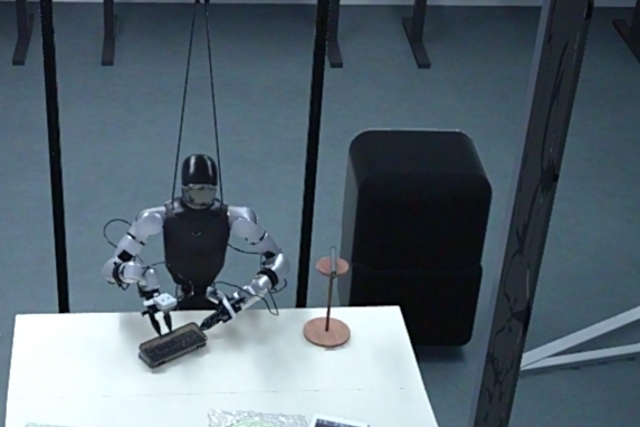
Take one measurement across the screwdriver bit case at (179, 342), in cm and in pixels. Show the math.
Actual size: about 21.4 cm
Edge pixels: (139, 359), (204, 332)
Size in the image = sqrt((204 - 139)^2 + (359 - 332)^2) = 70 px
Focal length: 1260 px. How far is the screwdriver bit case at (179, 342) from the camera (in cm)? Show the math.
Depth = focal length * actual size / size in the image = 1260 * 21.4 / 70 = 385.2 cm
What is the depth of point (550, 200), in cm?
264.8
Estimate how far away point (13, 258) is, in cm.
552.7
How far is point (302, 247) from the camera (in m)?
4.682
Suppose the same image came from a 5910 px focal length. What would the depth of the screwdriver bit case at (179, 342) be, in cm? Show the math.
Depth = focal length * actual size / size in the image = 5910 * 21.4 / 70 = 1806.8 cm
